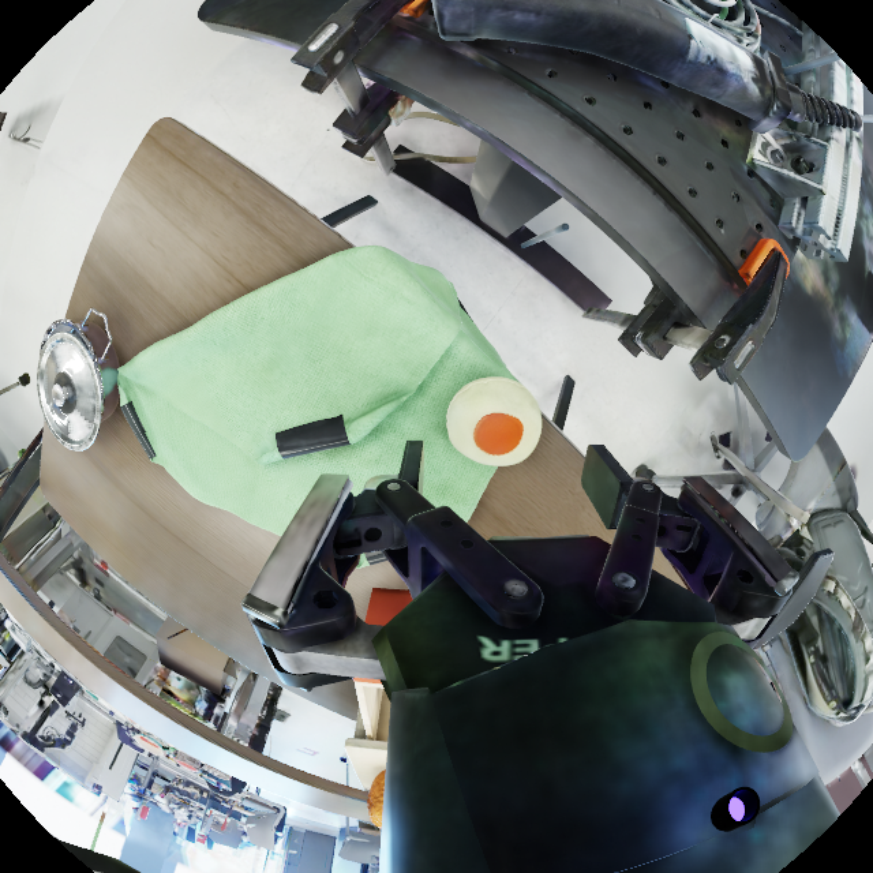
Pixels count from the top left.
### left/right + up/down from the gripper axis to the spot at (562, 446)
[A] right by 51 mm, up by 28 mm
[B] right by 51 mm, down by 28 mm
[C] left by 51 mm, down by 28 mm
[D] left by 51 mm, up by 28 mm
[B]

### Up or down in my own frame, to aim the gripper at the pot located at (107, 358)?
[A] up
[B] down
[A]

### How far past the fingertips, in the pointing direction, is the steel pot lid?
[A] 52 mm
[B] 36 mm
[B]

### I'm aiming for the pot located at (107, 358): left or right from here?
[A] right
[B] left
[B]

